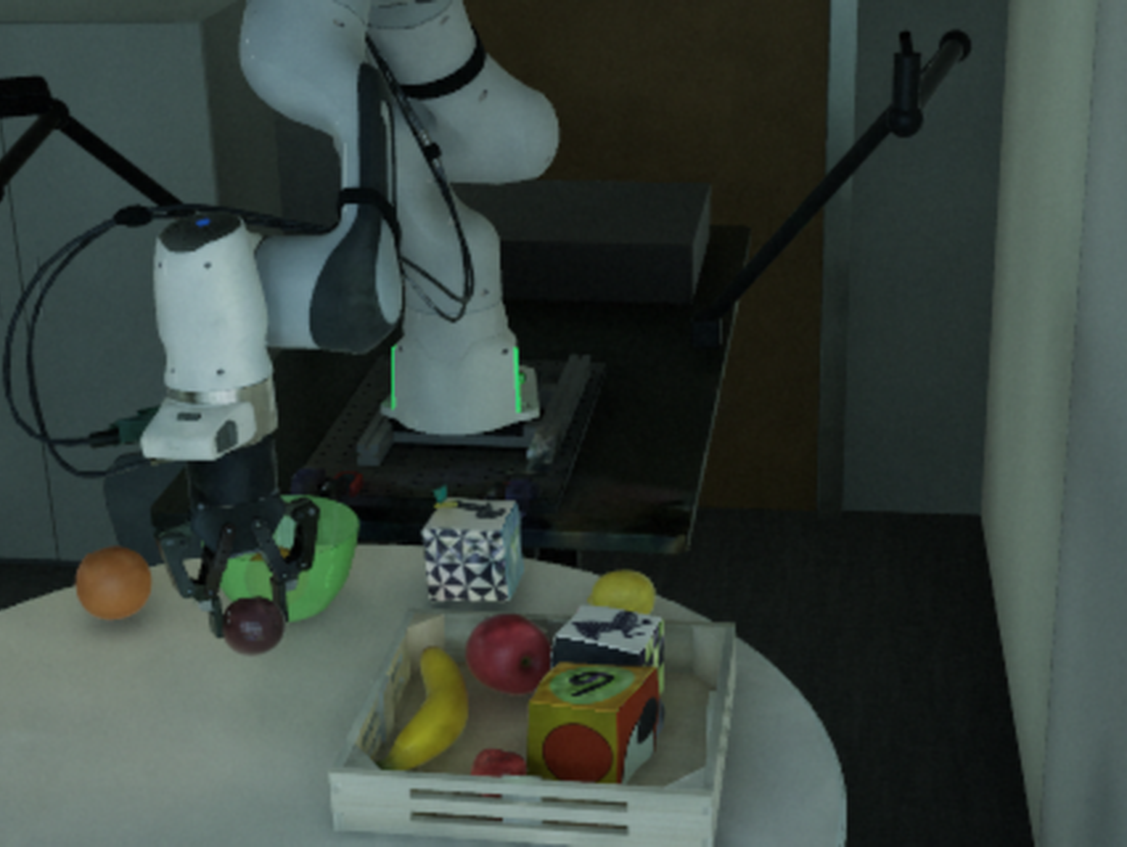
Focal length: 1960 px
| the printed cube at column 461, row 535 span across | 0.1 m |
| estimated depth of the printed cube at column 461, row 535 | 1.9 m |
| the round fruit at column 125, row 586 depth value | 1.9 m |
